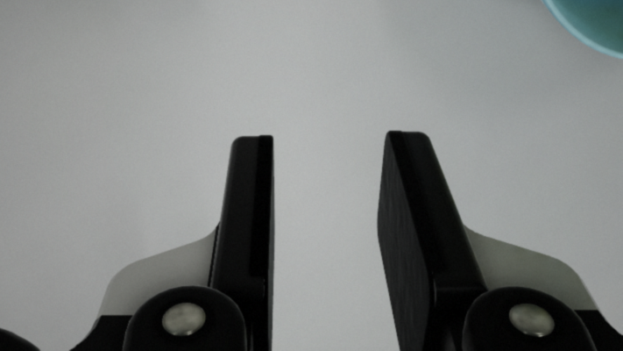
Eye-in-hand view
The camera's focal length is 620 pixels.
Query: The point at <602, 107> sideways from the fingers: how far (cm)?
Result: right by 11.5 cm
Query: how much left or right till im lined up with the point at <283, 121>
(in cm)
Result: left by 0.8 cm
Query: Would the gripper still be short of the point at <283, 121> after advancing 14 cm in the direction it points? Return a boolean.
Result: false
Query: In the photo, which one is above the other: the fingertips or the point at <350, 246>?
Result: the fingertips
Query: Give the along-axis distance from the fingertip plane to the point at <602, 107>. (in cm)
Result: 12.5 cm
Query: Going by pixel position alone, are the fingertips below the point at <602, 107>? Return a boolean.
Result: true
